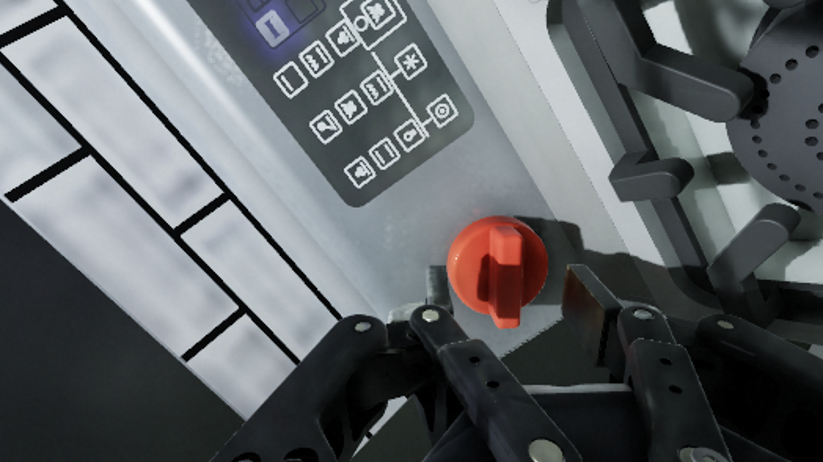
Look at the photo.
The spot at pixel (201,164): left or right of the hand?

From what I can see, left.

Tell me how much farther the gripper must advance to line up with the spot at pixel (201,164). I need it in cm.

Still 2.8 cm.

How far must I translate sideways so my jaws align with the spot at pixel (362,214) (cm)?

Something like 5.7 cm left.

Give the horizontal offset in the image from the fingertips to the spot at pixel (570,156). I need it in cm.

It's 2.3 cm right.

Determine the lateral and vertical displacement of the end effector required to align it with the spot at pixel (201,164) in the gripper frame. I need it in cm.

Go 11.9 cm left and 4.2 cm up.

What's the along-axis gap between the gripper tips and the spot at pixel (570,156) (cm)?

Roughly 1.0 cm.

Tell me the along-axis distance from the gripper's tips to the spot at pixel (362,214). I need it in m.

0.023 m from the fingertips.

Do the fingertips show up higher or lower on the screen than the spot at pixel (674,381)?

In the shot, the fingertips appear higher than the spot at pixel (674,381).

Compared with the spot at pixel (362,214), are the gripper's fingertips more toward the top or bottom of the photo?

The gripper's fingertips are closer to the bottom edge than the spot at pixel (362,214).

